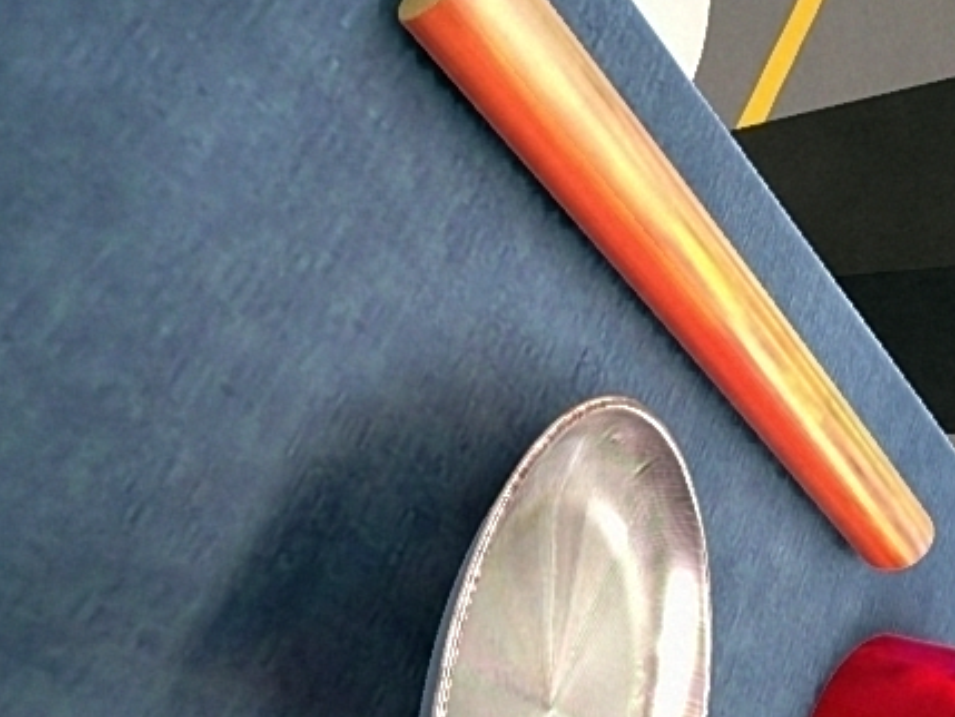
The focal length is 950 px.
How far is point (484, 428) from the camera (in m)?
0.22
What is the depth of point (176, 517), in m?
0.18
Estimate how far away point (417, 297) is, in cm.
20.7
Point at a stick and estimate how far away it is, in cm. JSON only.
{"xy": [838, 462], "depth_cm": 27.9}
